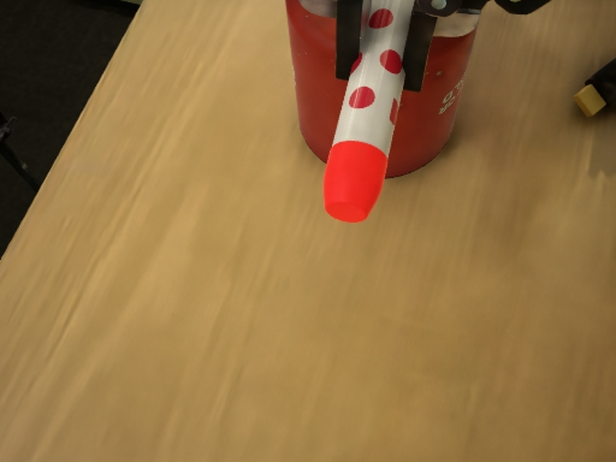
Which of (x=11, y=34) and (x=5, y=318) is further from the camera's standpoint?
(x=11, y=34)

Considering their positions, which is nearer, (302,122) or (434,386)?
(434,386)

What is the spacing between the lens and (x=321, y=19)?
278 millimetres

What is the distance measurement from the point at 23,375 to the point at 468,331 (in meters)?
0.21

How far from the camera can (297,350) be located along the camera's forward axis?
1.040 feet

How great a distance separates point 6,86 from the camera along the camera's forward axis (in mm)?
1336

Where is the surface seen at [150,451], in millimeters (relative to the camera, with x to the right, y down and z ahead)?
(-69, 97, 301)

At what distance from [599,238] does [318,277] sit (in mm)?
139

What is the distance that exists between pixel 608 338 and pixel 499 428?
0.07m

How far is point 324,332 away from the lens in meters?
0.32

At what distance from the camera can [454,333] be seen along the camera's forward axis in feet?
1.04

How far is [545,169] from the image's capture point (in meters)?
0.35

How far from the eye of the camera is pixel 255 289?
0.33 metres

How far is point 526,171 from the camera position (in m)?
0.35

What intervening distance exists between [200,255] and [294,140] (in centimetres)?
8.1

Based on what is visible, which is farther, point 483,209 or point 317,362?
point 483,209

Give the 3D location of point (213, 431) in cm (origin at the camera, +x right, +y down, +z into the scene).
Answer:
(-4.2, 8.9, 30.3)
